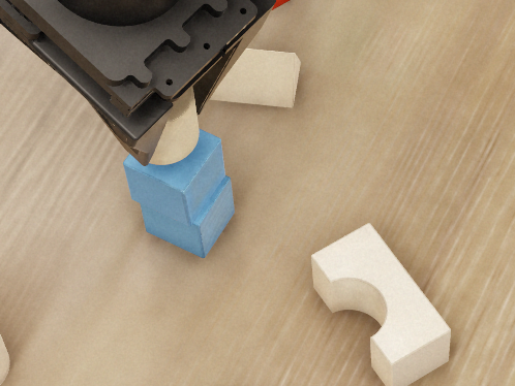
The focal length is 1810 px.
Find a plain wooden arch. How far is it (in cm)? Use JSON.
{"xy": [338, 282], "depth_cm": 75.0}
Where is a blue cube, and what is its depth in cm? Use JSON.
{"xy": [222, 201], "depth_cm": 77.7}
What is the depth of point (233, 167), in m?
0.81
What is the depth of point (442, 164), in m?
0.81
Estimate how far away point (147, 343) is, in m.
0.77
